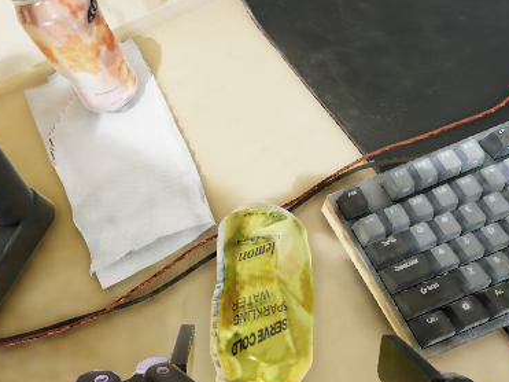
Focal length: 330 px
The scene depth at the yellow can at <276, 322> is 19.4 centimetres.
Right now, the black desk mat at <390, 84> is 29.6 centimetres from the gripper tips.
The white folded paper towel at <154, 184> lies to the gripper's left.
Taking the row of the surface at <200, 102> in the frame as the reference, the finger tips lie below it.
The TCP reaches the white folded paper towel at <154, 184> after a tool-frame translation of 9.6 centimetres left, 7.4 centimetres up and 15.6 centimetres forward.
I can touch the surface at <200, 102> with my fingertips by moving 5.6 centimetres left, 16.4 centimetres up and 22.5 centimetres forward.
